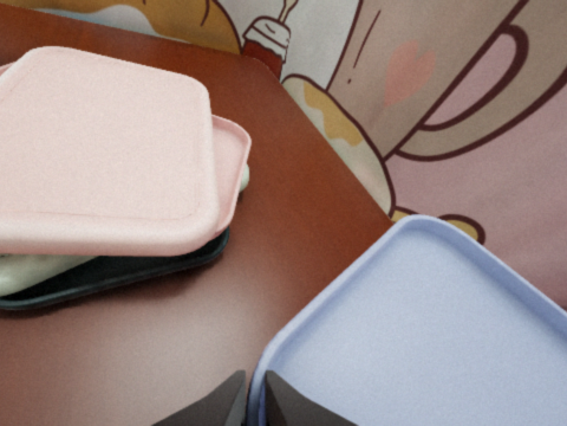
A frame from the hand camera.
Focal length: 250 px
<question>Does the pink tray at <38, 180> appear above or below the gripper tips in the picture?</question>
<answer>above</answer>
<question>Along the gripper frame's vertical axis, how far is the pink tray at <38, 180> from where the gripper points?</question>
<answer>up: 81 millimetres</answer>
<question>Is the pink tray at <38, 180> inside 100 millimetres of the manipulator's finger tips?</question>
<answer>nope</answer>
